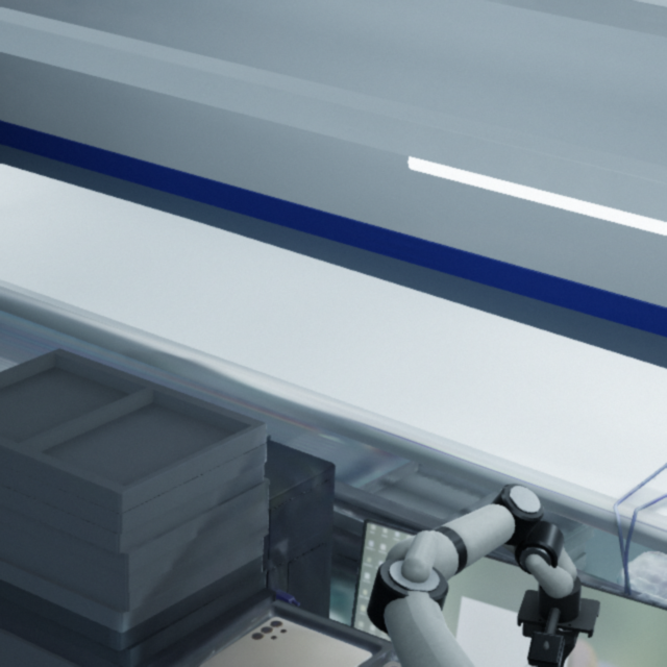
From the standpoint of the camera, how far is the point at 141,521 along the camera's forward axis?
290.8 cm

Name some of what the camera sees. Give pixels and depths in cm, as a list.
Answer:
- tray (380, 655): 302.8 cm

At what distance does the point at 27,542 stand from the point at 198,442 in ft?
0.91

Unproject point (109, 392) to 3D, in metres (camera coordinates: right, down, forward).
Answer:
(-0.334, 0.088, 3.219)

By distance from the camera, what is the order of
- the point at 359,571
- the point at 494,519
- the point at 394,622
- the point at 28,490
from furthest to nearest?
the point at 359,571, the point at 28,490, the point at 494,519, the point at 394,622

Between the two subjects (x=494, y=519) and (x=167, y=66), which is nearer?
(x=494, y=519)

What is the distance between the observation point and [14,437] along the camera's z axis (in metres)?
3.06

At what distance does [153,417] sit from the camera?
3.14 m

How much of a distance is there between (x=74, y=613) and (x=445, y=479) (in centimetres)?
137.1

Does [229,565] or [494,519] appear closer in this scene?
[494,519]

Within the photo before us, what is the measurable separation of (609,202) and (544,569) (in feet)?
1.67

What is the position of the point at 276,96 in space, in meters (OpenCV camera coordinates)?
(-0.076, -0.318, 2.895)

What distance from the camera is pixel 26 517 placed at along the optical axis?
3.00m

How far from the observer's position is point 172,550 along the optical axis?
297.6cm

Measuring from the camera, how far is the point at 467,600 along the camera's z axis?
10.574 feet

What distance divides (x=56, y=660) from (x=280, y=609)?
13.16 inches

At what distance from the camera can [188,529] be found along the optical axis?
9.809 ft

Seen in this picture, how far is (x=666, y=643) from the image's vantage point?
10.102 ft
